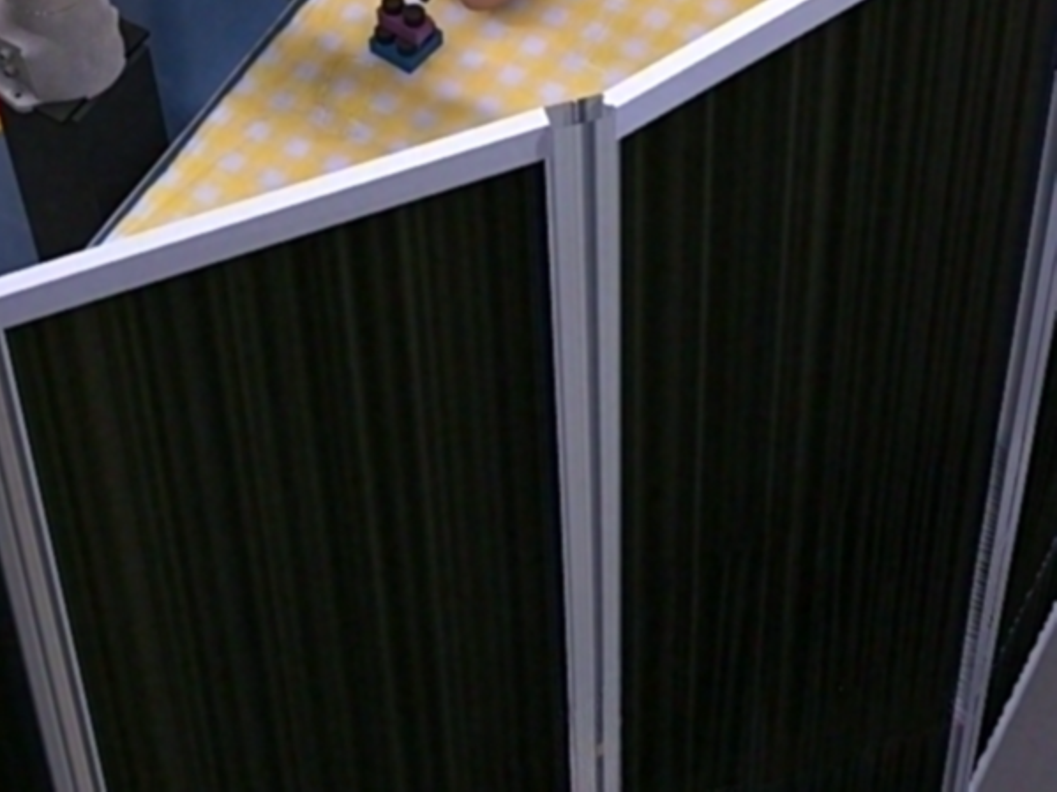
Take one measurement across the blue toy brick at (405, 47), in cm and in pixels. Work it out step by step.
Actual size: about 8.6 cm
Edge pixels: (369, 50), (440, 45)
Size in pixels = sqrt((440 - 369)^2 + (50 - 45)^2) = 71 px
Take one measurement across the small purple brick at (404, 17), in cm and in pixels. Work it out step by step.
Actual size: about 6.9 cm
Edge pixels: (381, 4), (431, 32)
Size in pixels = sqrt((431 - 381)^2 + (32 - 4)^2) = 57 px
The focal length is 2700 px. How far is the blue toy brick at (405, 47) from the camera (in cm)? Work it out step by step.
Distance from the camera = focal length * actual size / size in pixels = 2700 * 8.6 / 71 = 327.0 cm
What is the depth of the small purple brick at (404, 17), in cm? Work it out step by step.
Distance from the camera = focal length * actual size / size in pixels = 2700 * 6.9 / 57 = 326.8 cm
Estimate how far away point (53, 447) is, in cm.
195.7
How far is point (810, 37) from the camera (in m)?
1.969
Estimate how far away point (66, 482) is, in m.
1.996
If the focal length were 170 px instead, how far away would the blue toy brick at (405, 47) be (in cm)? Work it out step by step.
Distance from the camera = focal length * actual size / size in pixels = 170 * 8.6 / 71 = 20.6 cm
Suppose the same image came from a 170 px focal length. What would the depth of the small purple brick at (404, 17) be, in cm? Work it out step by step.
Distance from the camera = focal length * actual size / size in pixels = 170 * 6.9 / 57 = 20.6 cm
